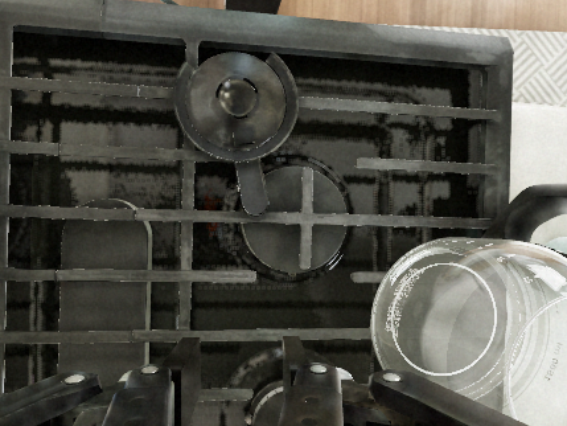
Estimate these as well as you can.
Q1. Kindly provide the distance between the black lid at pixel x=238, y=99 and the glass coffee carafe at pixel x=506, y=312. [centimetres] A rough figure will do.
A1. 25 centimeters

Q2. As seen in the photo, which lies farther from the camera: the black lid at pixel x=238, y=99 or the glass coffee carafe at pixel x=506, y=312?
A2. The black lid

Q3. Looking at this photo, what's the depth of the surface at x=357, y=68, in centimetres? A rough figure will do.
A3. 40 centimeters

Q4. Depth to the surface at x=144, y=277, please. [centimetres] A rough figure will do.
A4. 32 centimeters

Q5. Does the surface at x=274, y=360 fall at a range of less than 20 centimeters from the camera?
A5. No

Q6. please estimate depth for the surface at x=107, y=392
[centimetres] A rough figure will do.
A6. 10 centimeters

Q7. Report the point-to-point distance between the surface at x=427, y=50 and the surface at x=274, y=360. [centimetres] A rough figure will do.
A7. 33 centimeters

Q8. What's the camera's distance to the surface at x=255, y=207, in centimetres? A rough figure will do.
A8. 33 centimeters

